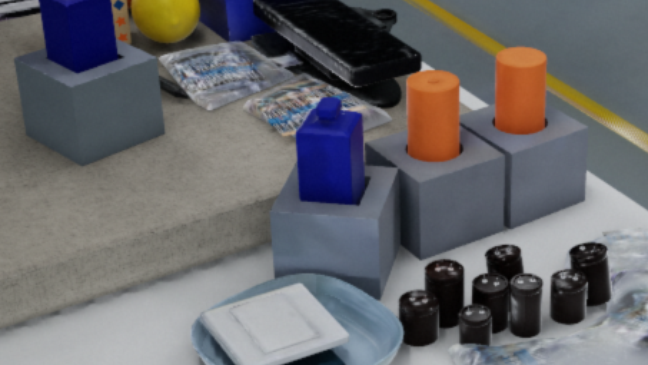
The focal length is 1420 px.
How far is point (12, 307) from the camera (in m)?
1.11
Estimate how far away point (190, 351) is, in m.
1.10
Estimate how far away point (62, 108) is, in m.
1.23
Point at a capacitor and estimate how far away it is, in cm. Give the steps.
Pixel: (424, 317)
Edge pixels: (418, 289), (418, 346)
Apparent size = 346 - 289 = 57 px
Real size: about 4.5 cm
Depth = focal length * real size / apparent size = 1420 * 4.5 / 57 = 112.1 cm
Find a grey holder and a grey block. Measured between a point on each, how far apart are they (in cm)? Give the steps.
Grey holder: pixel (435, 225), depth: about 121.4 cm
Grey block: pixel (115, 89), depth: about 124.4 cm
Difference across the image: about 30.7 cm
Depth difference = 124.4 - 121.4 = 3.0 cm
Distance = sqrt(difference across the image^2 + depth difference^2) = sqrt(30.7^2 + 3.0^2) = 30.8 cm
